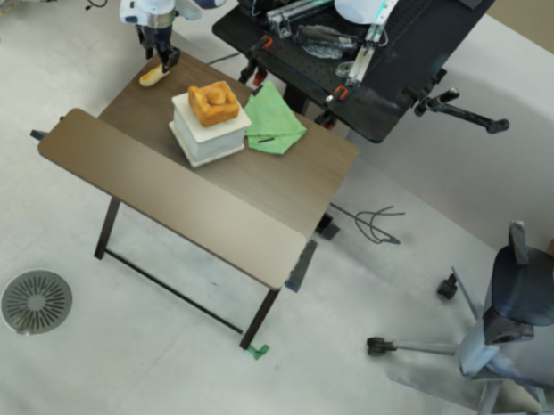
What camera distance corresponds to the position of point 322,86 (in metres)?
1.696

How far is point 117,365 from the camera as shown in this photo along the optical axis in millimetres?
1922

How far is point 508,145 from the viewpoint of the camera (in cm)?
274.1

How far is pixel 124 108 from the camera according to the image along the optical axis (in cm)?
155.5

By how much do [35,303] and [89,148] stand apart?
86.2 centimetres

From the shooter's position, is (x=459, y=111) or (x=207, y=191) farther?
(x=459, y=111)

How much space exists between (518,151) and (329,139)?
1.441 metres

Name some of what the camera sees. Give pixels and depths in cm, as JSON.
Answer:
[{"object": "green towel", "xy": [268, 104], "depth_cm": 163.3}, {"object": "white box", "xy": [197, 142], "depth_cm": 141.8}]

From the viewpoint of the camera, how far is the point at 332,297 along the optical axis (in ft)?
7.217

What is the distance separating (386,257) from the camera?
2327mm

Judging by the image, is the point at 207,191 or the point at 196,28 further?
the point at 196,28

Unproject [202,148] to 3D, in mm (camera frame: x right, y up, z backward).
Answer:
(-184, 146, -1460)

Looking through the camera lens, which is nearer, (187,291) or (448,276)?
(187,291)

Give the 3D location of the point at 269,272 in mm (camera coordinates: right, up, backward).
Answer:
(-16, -139, -1277)

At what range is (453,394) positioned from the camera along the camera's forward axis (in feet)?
6.944

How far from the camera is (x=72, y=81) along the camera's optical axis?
2.426 metres

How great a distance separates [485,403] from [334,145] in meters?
1.005

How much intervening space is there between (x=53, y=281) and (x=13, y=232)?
0.237m
